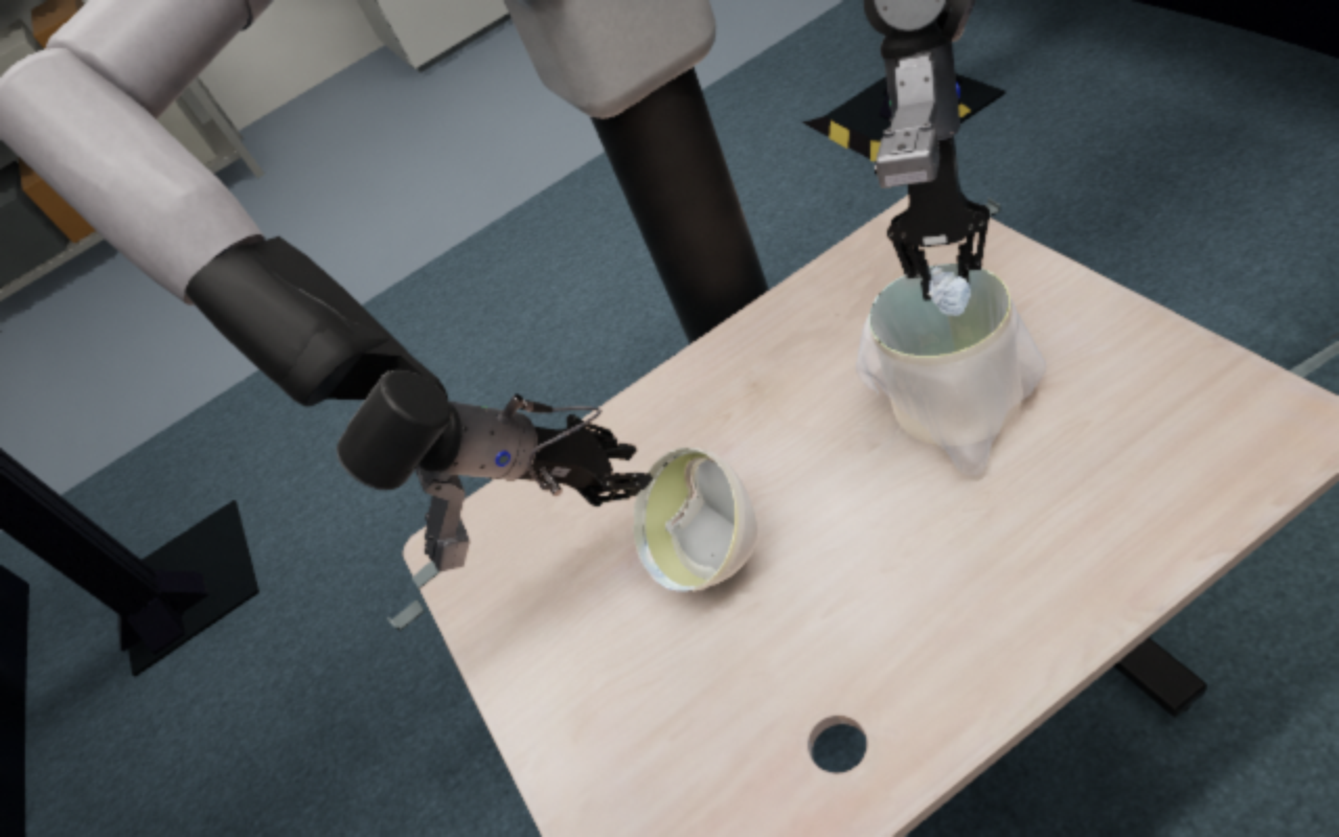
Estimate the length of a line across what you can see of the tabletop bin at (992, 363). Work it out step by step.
Actual size ~ 17.3 cm
Edges: (876, 298), (1020, 405)
Size in the image = sqrt((1020 - 876)**2 + (405 - 298)**2) = 179 px
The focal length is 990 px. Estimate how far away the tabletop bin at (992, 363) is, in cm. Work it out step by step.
Depth = focal length * actual size / size in the image = 990 * 17.3 / 179 = 95.7 cm
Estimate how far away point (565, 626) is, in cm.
99.3
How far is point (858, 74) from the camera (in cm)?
261.0
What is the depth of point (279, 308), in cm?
70.6
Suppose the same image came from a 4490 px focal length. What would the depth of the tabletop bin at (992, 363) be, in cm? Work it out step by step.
Depth = focal length * actual size / size in the image = 4490 * 17.3 / 179 = 433.9 cm
